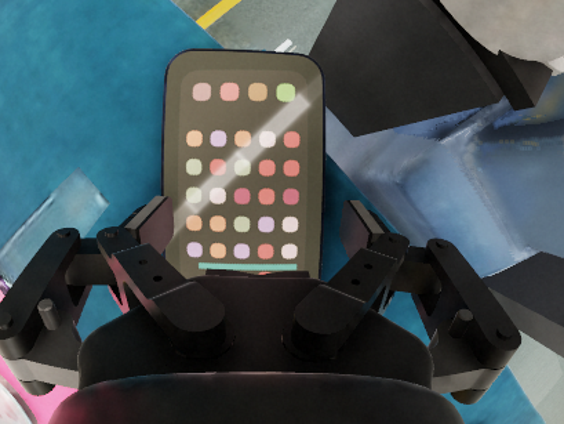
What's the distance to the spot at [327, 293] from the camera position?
It's about 2.7 in away.
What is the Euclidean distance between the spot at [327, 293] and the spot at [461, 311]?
Just about 1.6 in.
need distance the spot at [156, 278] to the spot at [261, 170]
approx 3.4 in
